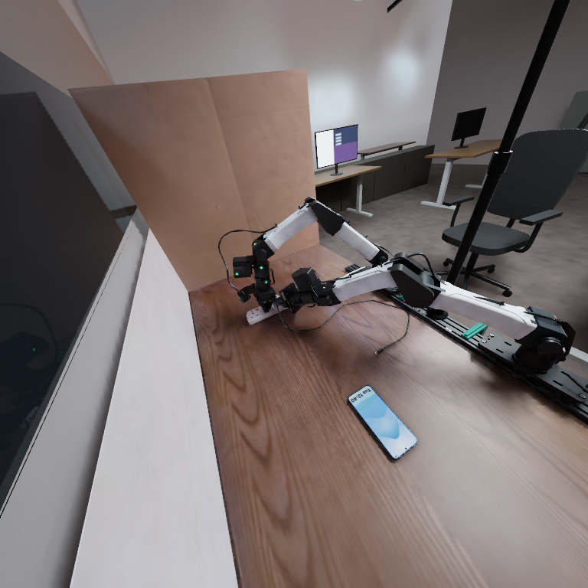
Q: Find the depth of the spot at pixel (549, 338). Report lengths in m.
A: 0.443 meters.
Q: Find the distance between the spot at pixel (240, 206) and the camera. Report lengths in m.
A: 1.047 meters.
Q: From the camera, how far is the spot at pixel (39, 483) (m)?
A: 0.198 meters.
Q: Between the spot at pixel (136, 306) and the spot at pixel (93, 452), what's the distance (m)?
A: 0.266 meters.
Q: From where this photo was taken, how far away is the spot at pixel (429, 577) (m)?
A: 0.334 meters.
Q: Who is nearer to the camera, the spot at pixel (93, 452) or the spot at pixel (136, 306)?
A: The spot at pixel (93, 452).
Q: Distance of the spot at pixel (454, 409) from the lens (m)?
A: 0.514 meters.
